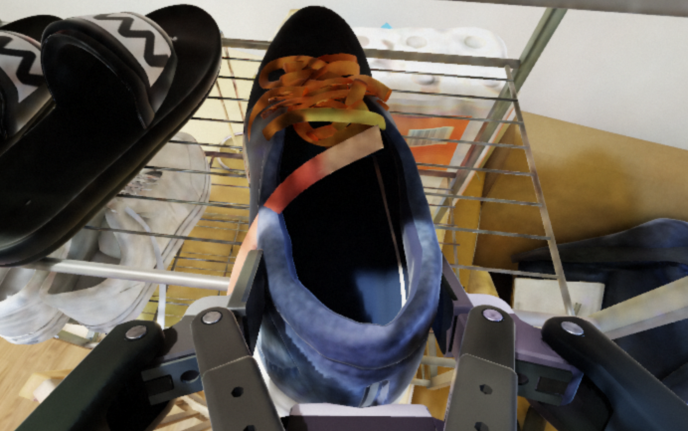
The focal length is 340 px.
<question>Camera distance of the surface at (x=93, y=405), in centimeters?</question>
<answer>6.5</answer>
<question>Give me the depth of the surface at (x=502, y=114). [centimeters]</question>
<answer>43.2</answer>
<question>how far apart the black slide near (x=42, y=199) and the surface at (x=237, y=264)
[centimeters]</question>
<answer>19.4</answer>
